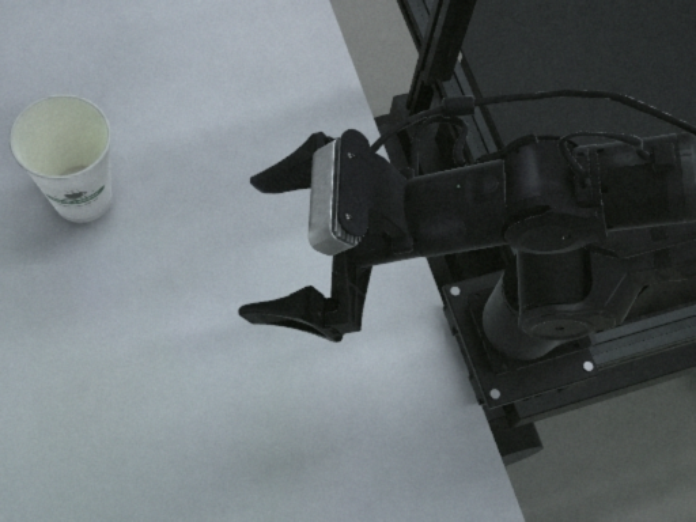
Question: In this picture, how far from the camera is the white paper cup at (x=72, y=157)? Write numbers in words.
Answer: Ninety centimetres.

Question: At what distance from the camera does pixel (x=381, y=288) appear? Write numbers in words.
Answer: Ninety-one centimetres.

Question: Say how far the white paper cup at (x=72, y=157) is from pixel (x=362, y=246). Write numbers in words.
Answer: Forty centimetres.

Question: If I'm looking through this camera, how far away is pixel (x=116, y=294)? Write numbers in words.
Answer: Eighty-eight centimetres.

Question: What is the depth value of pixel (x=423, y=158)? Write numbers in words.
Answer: One hundred fifty-five centimetres.

